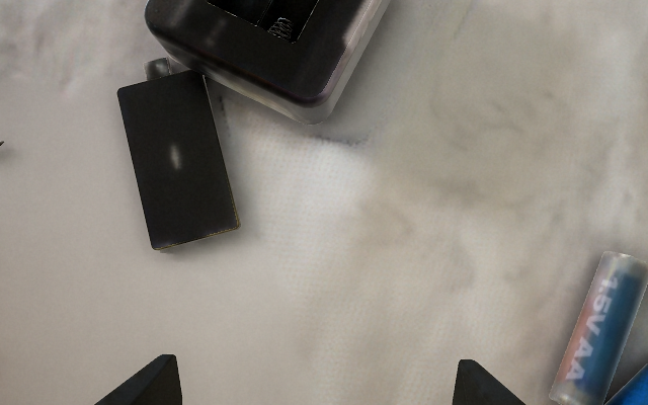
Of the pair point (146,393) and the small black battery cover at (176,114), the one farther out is the small black battery cover at (176,114).
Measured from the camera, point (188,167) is 17 cm away.
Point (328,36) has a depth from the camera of 15 cm.
